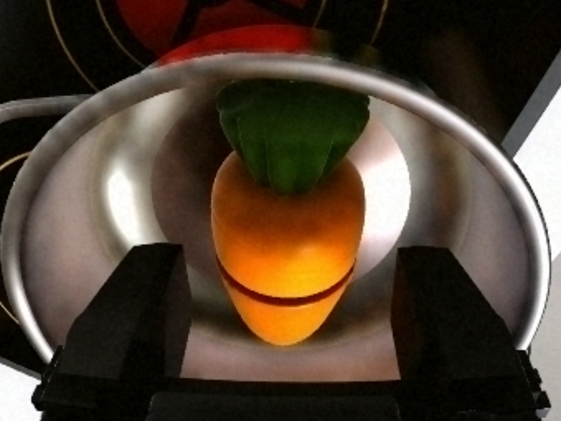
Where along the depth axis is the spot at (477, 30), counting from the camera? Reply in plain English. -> The camera is separated from the spot at (477, 30) by 11.8 centimetres.
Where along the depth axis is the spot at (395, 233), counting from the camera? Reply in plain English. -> The camera is separated from the spot at (395, 233) by 15.4 centimetres.
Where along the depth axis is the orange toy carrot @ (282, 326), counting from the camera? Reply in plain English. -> The camera is separated from the orange toy carrot @ (282, 326) by 12.9 centimetres.
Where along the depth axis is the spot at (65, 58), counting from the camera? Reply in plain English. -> The camera is separated from the spot at (65, 58) by 12.7 centimetres.
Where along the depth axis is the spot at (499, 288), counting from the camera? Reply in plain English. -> The camera is separated from the spot at (499, 288) by 11.7 centimetres.
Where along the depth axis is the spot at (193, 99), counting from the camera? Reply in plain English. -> The camera is separated from the spot at (193, 99) by 13.1 centimetres.
